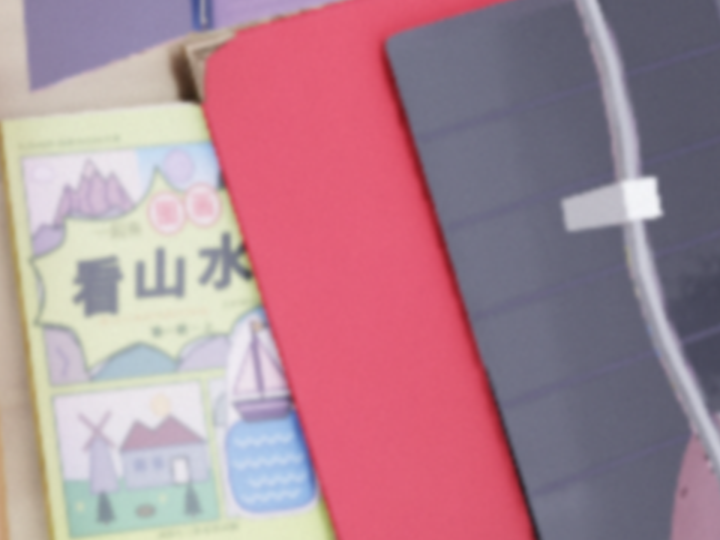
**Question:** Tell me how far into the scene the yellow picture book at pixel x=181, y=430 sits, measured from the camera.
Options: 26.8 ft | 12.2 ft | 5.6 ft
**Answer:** 5.6 ft

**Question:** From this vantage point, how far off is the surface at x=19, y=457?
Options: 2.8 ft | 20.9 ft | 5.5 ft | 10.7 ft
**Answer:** 5.5 ft

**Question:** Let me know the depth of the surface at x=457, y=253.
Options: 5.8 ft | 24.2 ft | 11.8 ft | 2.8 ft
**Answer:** 5.8 ft

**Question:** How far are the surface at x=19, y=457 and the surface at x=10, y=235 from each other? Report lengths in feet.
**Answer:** 0.3 ft

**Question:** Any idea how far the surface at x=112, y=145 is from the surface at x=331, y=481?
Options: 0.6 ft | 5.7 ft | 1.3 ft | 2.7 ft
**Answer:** 0.6 ft

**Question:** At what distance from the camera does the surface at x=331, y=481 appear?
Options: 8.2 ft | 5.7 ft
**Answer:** 5.7 ft

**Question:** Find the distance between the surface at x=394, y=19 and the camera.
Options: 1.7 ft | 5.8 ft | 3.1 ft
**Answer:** 5.8 ft

